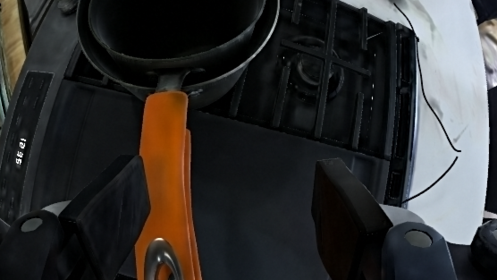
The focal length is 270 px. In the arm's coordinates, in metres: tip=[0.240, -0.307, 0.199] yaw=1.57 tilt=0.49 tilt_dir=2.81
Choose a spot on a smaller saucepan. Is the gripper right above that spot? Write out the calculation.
Smaller saucepan: at (177, 36)
Spot straight below the gripper: (209, 176)
Error right in the image ≈ -0.050 m
Error up in the image ≈ 0.182 m
Image right, in the arm's axes = (cos(yaw), sin(yaw)) = (cos(1.57), sin(1.57)) = (0.001, 1.000)
Image up, in the arm's axes = (-sin(yaw), cos(yaw)) = (-1.000, 0.001)
Move = error right × image right + error up × image up = -0.050 × (0.001, 1.000) + 0.182 × (-1.000, 0.001) = (-0.182, -0.050) m
New position = tip + move = (0.240, -0.307) + (-0.182, -0.050) = (0.058, -0.357) m
Length of the move = √((-0.182)² + (-0.050)²) = 0.189 m
Lined up (within 0.02 m)? 0.189 ≥ 0.02, so no
